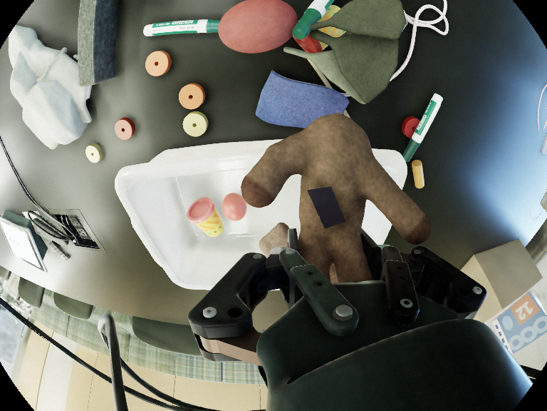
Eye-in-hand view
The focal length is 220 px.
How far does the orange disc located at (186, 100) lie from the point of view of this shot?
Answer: 0.247 m
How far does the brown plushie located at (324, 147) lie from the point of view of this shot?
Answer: 0.124 m
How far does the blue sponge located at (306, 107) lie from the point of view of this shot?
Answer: 0.252 m
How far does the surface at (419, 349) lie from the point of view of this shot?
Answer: 0.028 m
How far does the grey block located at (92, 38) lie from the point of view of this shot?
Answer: 0.137 m
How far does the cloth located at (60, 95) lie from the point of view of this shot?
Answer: 0.173 m
